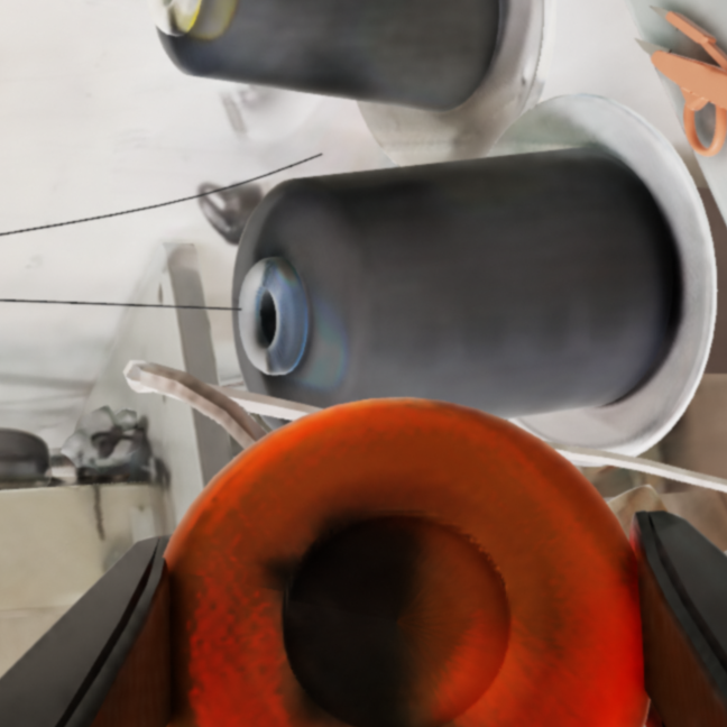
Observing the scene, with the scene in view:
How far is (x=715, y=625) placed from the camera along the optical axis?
7.6 cm

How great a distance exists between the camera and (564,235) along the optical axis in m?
0.355

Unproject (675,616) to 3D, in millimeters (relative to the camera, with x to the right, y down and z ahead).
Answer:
(21, 17, 77)

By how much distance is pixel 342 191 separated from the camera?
0.325m

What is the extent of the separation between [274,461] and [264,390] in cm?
25.8

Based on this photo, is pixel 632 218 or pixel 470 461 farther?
pixel 632 218

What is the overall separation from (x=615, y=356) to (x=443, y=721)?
0.302 metres

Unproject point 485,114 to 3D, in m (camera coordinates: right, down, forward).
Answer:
(0.050, -0.102, 0.475)

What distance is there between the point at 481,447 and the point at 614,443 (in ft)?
1.059

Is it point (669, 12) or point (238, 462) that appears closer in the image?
point (238, 462)

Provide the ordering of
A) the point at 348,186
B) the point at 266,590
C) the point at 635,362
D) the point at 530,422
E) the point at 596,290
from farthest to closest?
the point at 530,422
the point at 635,362
the point at 596,290
the point at 348,186
the point at 266,590

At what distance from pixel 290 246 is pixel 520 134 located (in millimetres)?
141

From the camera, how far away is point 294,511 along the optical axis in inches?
3.64

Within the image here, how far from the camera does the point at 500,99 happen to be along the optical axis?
0.466 m

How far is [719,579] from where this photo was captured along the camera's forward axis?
0.272 ft

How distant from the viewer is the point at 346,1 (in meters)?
0.406

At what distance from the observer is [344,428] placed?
9.6cm
